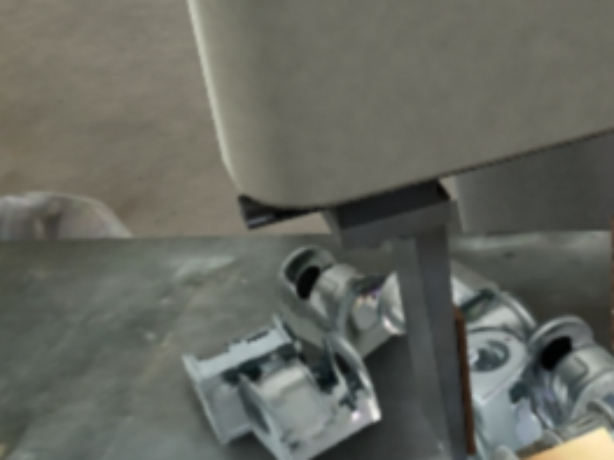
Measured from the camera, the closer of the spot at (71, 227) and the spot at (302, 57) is the spot at (302, 57).
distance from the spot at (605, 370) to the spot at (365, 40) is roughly nineteen centimetres
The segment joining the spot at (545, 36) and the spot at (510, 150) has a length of three centimetres.
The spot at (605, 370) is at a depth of forty-three centimetres.
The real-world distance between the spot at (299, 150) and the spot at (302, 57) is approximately two centimetres.
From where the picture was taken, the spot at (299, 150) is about twenty-nine centimetres away.
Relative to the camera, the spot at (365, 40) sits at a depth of twenty-eight centimetres.
